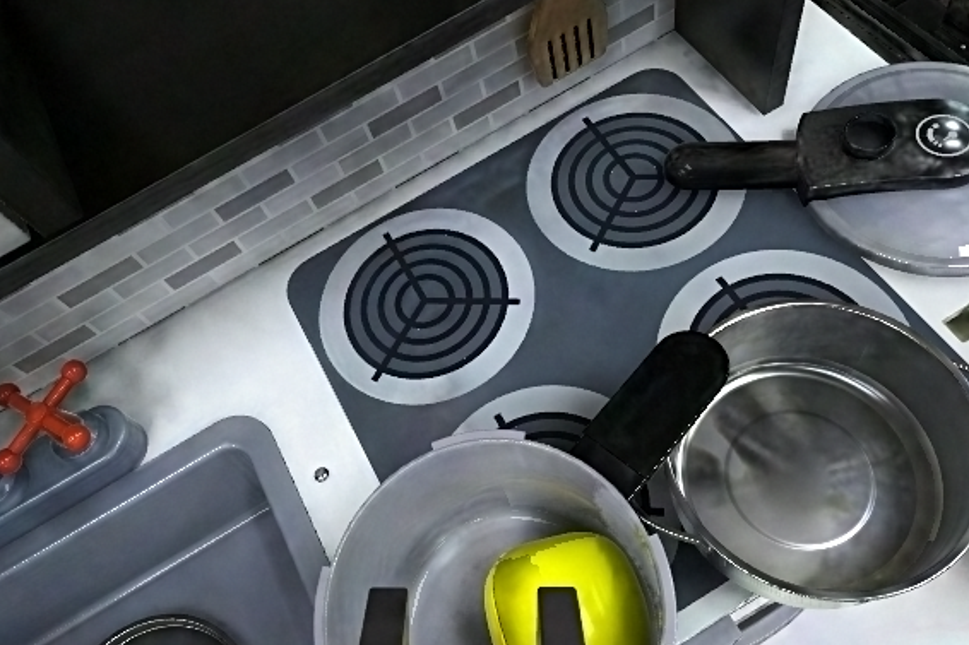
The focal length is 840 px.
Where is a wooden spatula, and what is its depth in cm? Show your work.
Position in the image: (574, 14)
Edges: (527, 51), (605, 6)
Span in the image = √((605 − 527)² + (51 − 6)²) = 90 px
Real span ≈ 4.8 cm
Distance from the camera = focal length × real span / span in the image = 840 × 4.8 / 90 = 44.8 cm
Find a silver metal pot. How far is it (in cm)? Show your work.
Position in the image: (865, 462)
Edges: (768, 599), (894, 318)
Span in the image = √((894 − 768)² + (599 − 318)²) = 308 px
Real span ≈ 12.3 cm
Distance from the camera = focal length × real span / span in the image = 840 × 12.3 / 308 = 33.5 cm
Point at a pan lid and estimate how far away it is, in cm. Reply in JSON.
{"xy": [885, 154], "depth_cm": 41.2}
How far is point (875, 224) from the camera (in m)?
0.41
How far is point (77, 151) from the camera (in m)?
0.26
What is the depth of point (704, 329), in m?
0.41
